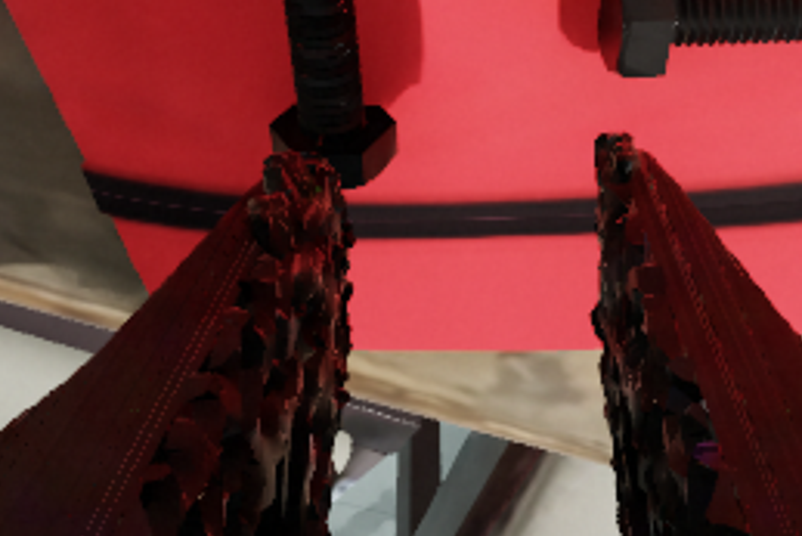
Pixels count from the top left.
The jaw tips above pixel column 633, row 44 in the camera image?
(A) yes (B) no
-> (B)
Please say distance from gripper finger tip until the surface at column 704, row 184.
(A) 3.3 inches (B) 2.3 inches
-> (B)
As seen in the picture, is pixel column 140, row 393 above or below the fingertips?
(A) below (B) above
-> (A)
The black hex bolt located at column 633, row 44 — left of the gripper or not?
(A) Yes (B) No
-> (B)
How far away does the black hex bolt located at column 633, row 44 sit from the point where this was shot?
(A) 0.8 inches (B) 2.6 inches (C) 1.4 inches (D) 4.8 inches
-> (D)
